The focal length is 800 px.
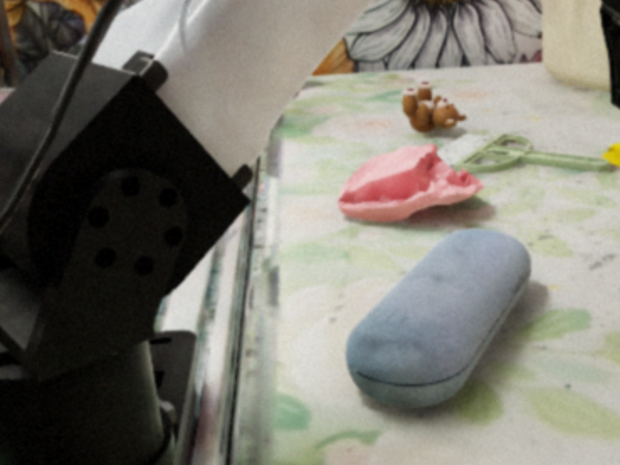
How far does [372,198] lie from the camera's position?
0.61 metres

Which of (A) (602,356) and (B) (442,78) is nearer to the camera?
(A) (602,356)

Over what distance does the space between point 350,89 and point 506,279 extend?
64.9 cm

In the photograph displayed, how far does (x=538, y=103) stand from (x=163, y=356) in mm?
661

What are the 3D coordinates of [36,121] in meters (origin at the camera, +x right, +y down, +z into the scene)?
(-0.087, -0.036, 0.265)

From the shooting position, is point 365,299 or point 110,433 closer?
point 110,433

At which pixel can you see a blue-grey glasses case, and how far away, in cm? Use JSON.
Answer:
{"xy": [434, 318], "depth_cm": 37.9}

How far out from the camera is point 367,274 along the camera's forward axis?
0.52 meters

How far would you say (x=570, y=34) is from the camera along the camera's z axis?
3.113 ft

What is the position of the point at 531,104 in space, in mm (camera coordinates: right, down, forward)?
(257, -148, 908)

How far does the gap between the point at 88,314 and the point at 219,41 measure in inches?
3.90

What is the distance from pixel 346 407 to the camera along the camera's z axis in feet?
1.25

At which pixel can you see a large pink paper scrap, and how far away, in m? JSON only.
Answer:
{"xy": [425, 183], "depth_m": 0.601}

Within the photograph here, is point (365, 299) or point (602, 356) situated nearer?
point (602, 356)

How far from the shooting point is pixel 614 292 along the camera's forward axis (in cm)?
46.5

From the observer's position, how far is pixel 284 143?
2.687 feet

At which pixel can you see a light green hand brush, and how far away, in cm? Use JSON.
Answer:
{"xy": [469, 148], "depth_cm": 74.5}

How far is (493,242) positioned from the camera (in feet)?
1.50

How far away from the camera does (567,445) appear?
338 mm
